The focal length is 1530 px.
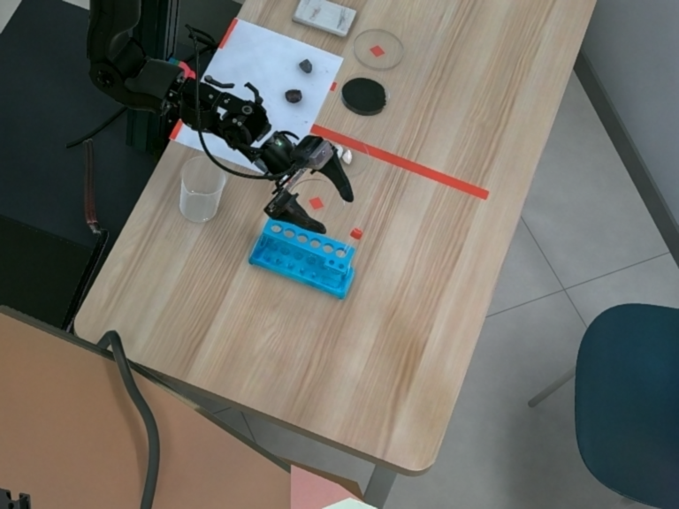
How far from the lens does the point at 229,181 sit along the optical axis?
2.566m

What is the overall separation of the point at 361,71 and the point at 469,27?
0.239 meters

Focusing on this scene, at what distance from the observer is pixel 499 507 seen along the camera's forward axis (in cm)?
314.4

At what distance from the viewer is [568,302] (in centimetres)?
343.0

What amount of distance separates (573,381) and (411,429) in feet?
3.390

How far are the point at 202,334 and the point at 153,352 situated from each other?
3.25 inches

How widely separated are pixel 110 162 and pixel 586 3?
94.3 cm

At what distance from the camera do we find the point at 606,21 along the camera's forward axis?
3600mm

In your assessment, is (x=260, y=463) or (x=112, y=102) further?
(x=112, y=102)

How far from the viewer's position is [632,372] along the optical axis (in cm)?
282.4

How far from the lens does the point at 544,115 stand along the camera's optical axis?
8.977 ft

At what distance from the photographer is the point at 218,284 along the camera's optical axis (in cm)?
246.0

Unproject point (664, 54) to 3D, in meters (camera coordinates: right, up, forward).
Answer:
(0.721, 0.444, 3.389)

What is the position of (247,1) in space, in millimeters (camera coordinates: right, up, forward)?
(-168, 460, 2778)

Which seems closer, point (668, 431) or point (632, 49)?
point (668, 431)

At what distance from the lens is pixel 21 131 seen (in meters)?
2.828

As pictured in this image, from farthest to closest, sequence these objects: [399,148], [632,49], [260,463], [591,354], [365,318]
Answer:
[632,49] → [591,354] → [399,148] → [365,318] → [260,463]
